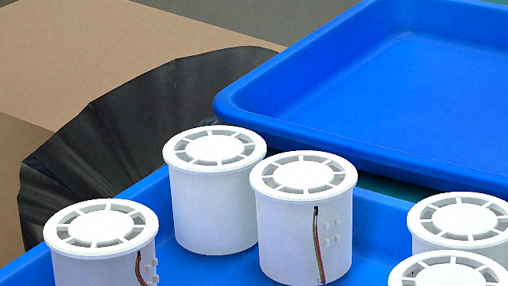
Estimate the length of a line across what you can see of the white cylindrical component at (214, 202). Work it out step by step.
Real size: about 7.4 cm
Endpoints: (214, 125), (214, 255)
Apparent size = 255 - 125 = 130 px
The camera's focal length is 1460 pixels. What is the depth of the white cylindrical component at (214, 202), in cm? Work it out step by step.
Depth = focal length * real size / apparent size = 1460 * 7.4 / 130 = 83.1 cm
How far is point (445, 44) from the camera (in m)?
1.075
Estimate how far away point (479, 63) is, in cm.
104.0
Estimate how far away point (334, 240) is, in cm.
76.5
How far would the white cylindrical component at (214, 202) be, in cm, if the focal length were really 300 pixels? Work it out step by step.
Depth = focal length * real size / apparent size = 300 * 7.4 / 130 = 17.1 cm
